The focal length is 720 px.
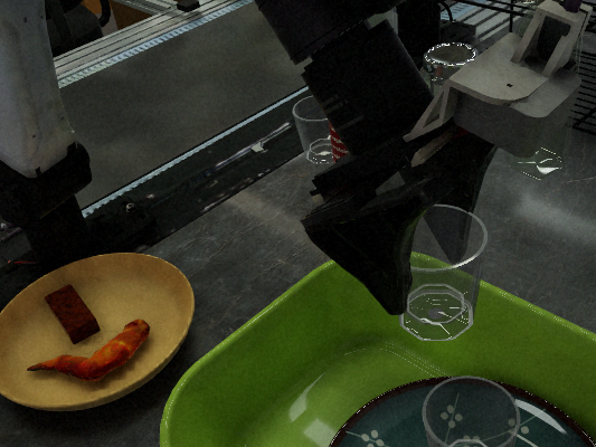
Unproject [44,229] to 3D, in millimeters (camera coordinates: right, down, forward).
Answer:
(-259, 6, 738)

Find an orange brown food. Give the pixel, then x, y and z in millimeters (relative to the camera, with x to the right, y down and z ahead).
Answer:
(124, 343), at (-159, 110, 663)

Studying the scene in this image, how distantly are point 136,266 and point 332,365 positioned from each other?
0.246m

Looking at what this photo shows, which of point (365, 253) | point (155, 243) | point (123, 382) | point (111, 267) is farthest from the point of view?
point (155, 243)

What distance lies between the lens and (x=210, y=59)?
3.898 feet

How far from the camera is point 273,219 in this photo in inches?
32.42

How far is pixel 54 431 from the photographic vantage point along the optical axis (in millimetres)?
625

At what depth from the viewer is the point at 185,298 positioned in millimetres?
708

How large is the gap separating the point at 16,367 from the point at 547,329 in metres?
0.477

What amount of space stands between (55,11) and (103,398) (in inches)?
64.97

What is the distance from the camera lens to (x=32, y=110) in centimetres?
62.8

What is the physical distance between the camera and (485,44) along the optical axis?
1104 millimetres

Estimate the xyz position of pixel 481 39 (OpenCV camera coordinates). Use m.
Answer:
(0.286, -0.287, 1.120)

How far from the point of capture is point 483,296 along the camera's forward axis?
58.0 cm

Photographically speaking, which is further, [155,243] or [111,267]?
[155,243]

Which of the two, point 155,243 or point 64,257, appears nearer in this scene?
point 64,257

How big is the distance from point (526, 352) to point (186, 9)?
1.031 metres

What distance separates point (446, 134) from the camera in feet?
1.206
